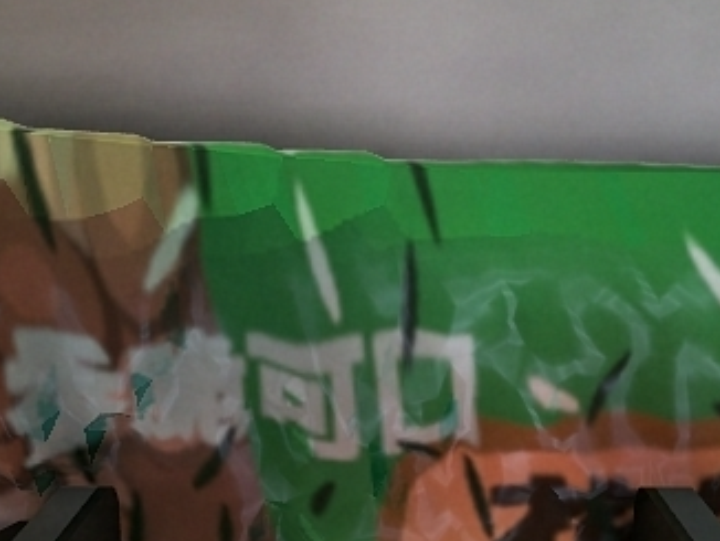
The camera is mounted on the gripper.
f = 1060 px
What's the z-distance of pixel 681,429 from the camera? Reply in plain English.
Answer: The depth is 5.8in.
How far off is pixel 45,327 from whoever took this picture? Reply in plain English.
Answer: Roughly 5.7in.
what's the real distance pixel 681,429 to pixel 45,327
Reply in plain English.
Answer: They're about 3.5in apart.
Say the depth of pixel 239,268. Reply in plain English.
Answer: Around 5.8in.
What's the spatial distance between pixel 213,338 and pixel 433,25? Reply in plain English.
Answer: 2.3in
